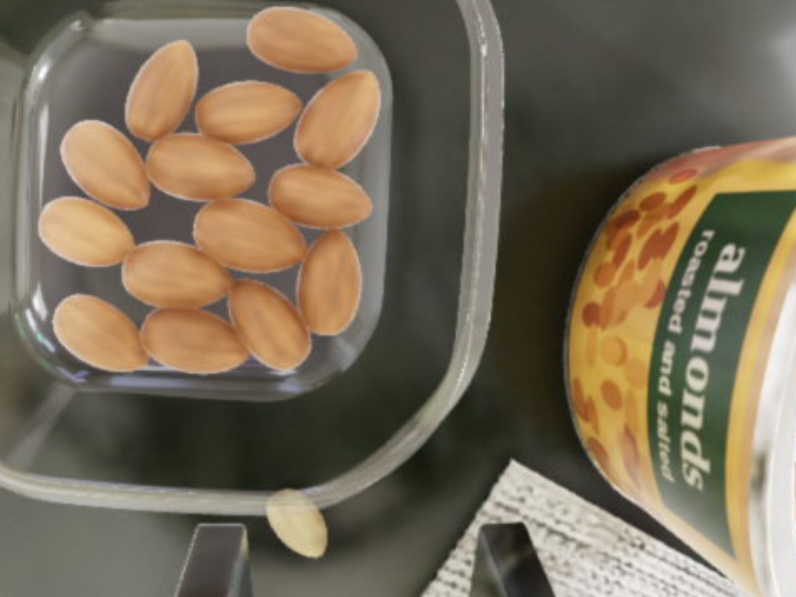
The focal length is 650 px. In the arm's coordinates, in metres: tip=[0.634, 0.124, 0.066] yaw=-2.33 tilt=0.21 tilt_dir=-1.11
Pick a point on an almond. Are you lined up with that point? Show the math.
Almond: pixel (152, 112)
Spot straight below the gripper: (343, 498)
Offset right in the image ≈ -0.033 m
Offset up in the image ≈ 0.074 m
Image right, in the arm's axes = (cos(yaw), sin(yaw)) = (cos(-2.33), sin(-2.33)) = (-0.688, -0.725)
Image up, in the arm's axes = (-sin(yaw), cos(yaw)) = (0.725, -0.688)
Move = offset right × image right + offset up × image up = -0.033 × (-0.688, -0.725) + 0.074 × (0.725, -0.688) = (0.076, -0.027) m
Goal = tip + move = (0.634, 0.124) + (0.076, -0.027) = (0.710, 0.097) m
Length of the move = √(0.076² + (-0.027)²) = 0.081 m
Lined up (within 0.02 m)? 0.081 ≥ 0.02, so no
